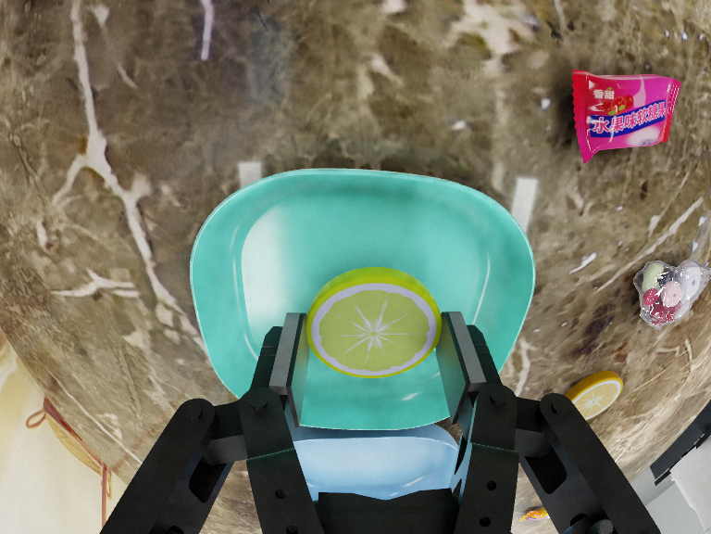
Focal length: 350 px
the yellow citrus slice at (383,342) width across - 5cm
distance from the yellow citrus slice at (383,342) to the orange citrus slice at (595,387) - 16cm
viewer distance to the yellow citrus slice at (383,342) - 13cm
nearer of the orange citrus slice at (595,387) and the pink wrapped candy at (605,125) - The pink wrapped candy
